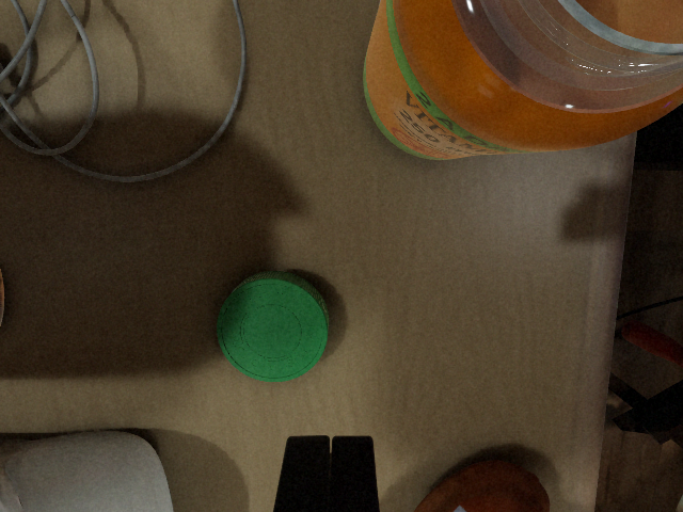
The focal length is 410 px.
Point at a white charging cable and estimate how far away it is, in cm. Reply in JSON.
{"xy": [35, 26], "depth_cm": 21.5}
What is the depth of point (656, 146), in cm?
56.2
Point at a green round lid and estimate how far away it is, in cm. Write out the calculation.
Position in the image: (255, 329)
Endpoints: (216, 326), (328, 326)
Span in the image = 328 - 216 = 112 px
Actual span ~ 6.9 cm
Distance = focal length * actual span / span in the image = 410 * 6.9 / 112 = 25.3 cm
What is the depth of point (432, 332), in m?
0.28
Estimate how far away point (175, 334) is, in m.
0.28
